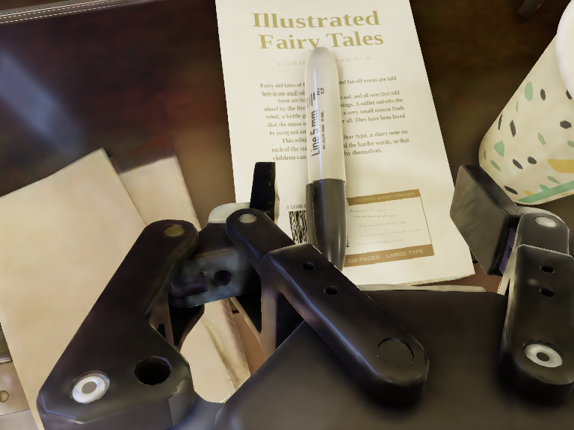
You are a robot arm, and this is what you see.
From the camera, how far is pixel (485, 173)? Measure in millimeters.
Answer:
154 mm
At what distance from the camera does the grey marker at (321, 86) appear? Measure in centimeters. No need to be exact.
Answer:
26 cm
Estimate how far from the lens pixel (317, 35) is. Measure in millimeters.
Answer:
288 mm
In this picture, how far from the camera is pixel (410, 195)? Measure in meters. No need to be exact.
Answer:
0.26 m
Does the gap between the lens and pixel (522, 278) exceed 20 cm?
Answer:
No
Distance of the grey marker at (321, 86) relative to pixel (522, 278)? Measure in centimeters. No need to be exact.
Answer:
19 cm
